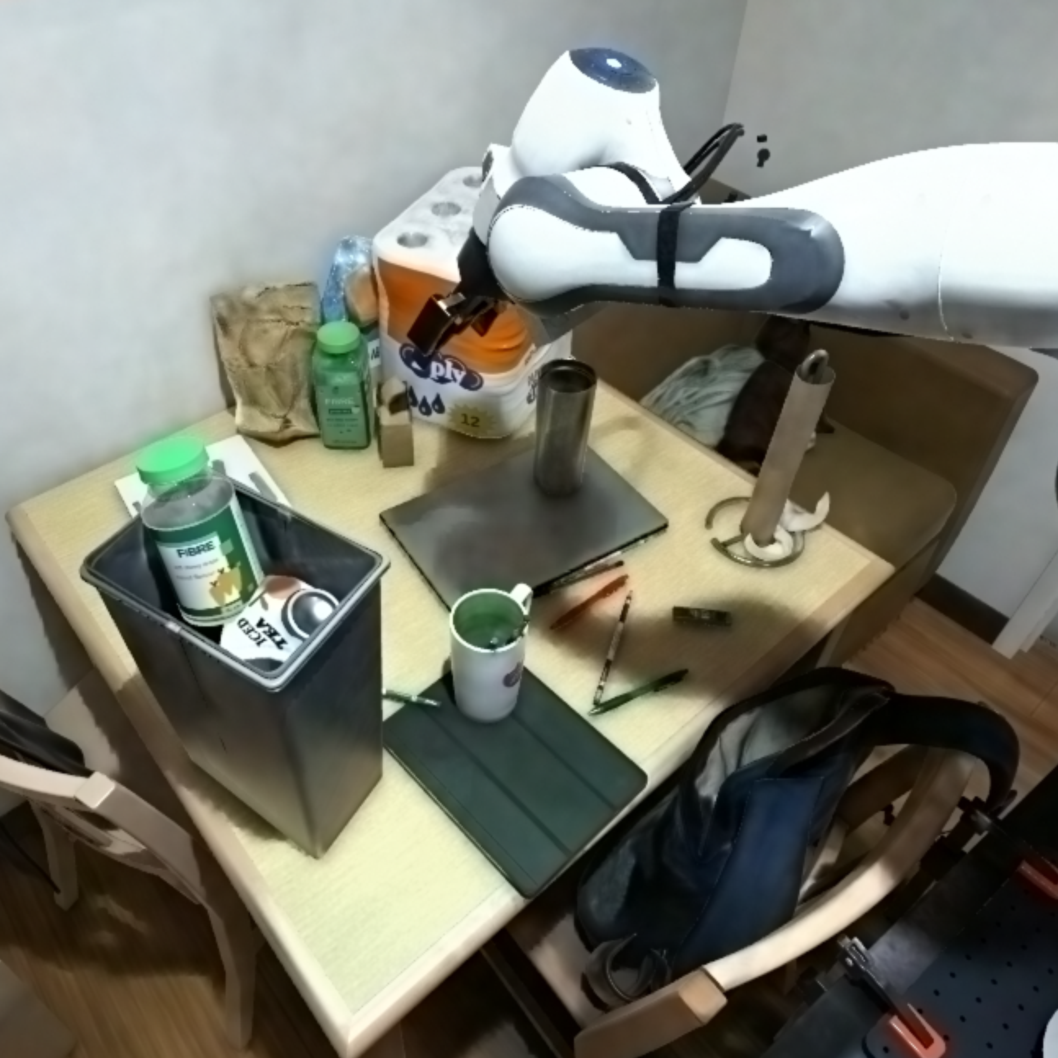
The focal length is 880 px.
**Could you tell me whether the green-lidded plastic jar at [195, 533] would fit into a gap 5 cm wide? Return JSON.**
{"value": false}

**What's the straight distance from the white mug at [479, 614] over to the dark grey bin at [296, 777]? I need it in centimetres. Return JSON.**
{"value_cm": 29.4}

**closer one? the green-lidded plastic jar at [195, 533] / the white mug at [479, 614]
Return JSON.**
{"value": "green-lidded plastic jar"}

